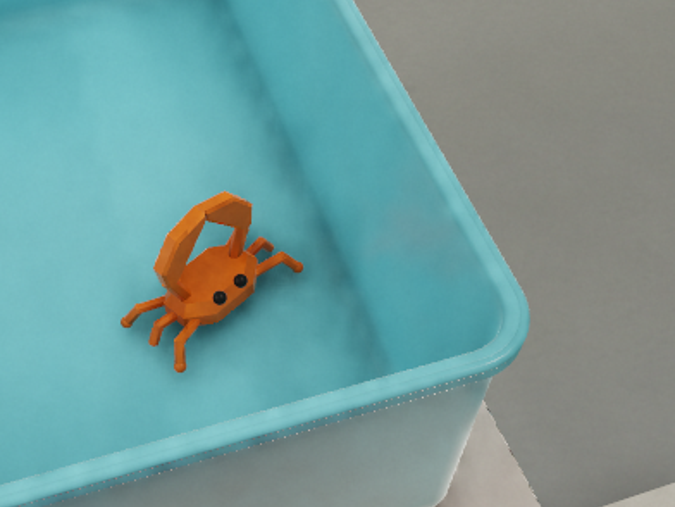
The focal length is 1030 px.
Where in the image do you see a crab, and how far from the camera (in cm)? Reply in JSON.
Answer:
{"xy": [204, 299], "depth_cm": 35.2}

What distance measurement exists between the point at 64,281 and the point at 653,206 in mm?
1143

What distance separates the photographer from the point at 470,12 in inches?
65.33

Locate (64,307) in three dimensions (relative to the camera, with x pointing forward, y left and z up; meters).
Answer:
(0.367, 0.098, -0.020)

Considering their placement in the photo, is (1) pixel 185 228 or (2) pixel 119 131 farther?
(2) pixel 119 131

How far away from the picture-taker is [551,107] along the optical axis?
1.515m

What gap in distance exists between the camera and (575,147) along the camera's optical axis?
4.799ft

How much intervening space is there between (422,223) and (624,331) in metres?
1.026

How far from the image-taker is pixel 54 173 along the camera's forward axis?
1.348 feet

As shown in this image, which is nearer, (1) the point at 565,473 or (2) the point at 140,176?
(2) the point at 140,176

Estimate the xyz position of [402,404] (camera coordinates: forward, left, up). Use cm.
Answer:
(24.8, -1.5, -3.6)

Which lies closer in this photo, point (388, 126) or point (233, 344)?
point (388, 126)

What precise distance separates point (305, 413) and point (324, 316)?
13.7cm

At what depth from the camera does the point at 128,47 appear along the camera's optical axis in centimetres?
46.2

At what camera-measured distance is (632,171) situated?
1432mm

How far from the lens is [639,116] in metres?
1.503

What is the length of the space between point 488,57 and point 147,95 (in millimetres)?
1211

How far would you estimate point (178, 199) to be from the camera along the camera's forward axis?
40.2 cm
